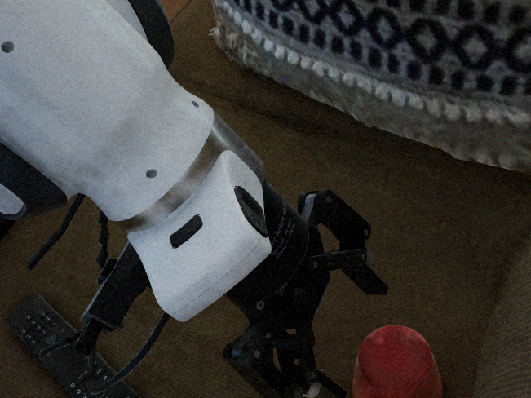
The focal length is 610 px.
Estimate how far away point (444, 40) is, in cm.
53.5
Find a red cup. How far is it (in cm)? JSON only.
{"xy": [386, 386], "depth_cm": 45.4}
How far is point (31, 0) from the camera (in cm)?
26.3
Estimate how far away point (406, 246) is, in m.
0.601
